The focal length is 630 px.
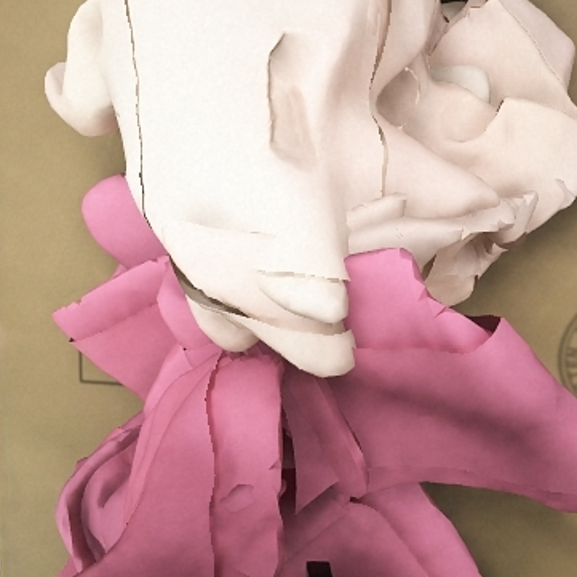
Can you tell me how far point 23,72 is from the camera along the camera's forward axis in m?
0.286

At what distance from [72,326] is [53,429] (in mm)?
85

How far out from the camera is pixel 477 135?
203mm

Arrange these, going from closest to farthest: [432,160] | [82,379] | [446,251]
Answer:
[432,160] < [446,251] < [82,379]

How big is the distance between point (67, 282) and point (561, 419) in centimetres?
22.0

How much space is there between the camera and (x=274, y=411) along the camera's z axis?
0.147 m

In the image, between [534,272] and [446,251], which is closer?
[446,251]

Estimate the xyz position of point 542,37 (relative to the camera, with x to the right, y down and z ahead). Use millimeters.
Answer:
(84, -83, 217)

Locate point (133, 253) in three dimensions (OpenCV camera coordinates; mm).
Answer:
(-62, -14, 249)

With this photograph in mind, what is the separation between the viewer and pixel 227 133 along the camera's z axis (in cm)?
14.3

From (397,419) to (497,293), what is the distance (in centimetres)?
9.1

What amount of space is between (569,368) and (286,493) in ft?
0.368

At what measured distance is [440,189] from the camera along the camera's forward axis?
0.157 metres

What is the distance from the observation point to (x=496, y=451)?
159mm

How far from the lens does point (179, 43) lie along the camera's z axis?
0.514 feet

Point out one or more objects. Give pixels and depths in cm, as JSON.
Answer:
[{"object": "peach cloth", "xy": [229, 26], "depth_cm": 15.4}]

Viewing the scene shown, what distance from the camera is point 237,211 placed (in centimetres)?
13.8

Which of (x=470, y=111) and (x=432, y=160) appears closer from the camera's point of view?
(x=432, y=160)
